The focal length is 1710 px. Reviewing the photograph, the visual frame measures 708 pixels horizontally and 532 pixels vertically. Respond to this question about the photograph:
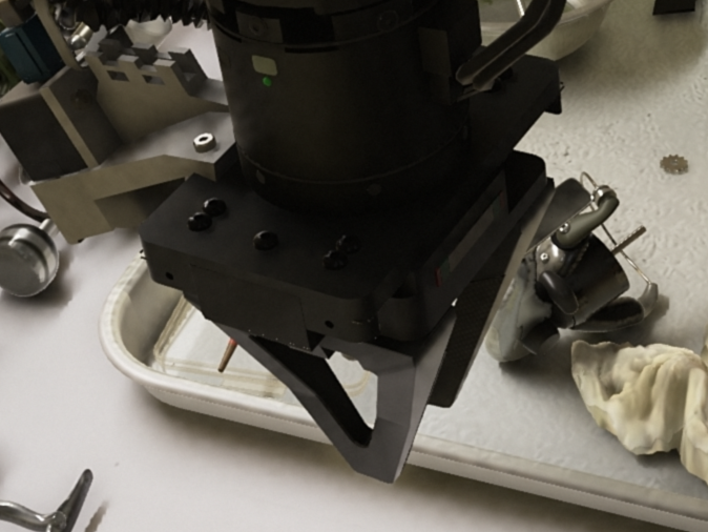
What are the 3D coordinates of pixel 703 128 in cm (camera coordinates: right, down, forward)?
(17.2, -6.8, 84.4)

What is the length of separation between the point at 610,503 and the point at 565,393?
0.071 meters

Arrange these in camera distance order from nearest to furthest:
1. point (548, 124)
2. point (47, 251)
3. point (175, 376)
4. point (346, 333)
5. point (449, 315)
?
point (346, 333)
point (449, 315)
point (175, 376)
point (47, 251)
point (548, 124)

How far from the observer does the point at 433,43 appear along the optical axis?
1.229 feet

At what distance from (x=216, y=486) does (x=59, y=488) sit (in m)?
0.066

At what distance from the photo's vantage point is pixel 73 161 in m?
0.462

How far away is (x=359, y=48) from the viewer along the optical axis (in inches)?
14.54

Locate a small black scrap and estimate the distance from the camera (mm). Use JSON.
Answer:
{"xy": [663, 6], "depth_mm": 924}

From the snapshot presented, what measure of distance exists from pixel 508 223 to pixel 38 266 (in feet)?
1.310

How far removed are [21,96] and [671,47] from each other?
512 mm

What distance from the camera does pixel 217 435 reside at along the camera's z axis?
72.0 cm

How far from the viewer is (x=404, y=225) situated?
392mm

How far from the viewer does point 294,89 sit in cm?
37.7

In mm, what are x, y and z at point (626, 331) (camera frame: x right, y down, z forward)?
(118, 28, 741)

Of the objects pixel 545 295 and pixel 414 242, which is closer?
pixel 414 242

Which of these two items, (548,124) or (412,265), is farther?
(548,124)

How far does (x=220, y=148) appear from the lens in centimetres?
41.7

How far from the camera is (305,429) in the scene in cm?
70.2
